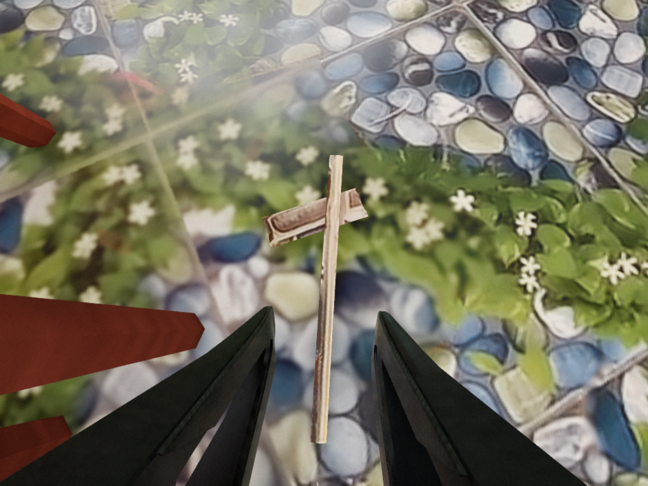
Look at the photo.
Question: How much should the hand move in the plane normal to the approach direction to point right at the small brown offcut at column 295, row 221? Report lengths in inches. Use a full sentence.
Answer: The alignment correction needed for the small brown offcut at column 295, row 221 in the tool frame is 1.3 inches left and 0.6 inches down.

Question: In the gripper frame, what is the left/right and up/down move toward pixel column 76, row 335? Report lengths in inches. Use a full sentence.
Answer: To line the gripper up with pixel column 76, row 335 in its own frame, it should move 4.7 inches left and 0.9 inches down.

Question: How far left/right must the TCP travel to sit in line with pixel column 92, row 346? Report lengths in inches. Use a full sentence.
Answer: The sideways correction needed to align the end effector with pixel column 92, row 346 is 4.7 inches left.

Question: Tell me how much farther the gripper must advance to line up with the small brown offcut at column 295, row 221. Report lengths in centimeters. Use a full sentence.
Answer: Ignoring sideways offset, the small brown offcut at column 295, row 221 is ahead of the fingertips along the tool axis by 13.9 centimeters.

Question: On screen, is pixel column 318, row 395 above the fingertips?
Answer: Nope.

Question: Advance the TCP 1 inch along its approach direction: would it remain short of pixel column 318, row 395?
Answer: Yep.

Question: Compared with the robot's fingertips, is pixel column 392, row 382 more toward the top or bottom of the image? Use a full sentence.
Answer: Pixel column 392, row 382 is closer to the bottom edge than the robot's fingertips.

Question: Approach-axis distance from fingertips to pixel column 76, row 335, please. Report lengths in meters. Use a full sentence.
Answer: The forward distance from the fingertips along the gripper's axis to pixel column 76, row 335 is 0.008 meters.

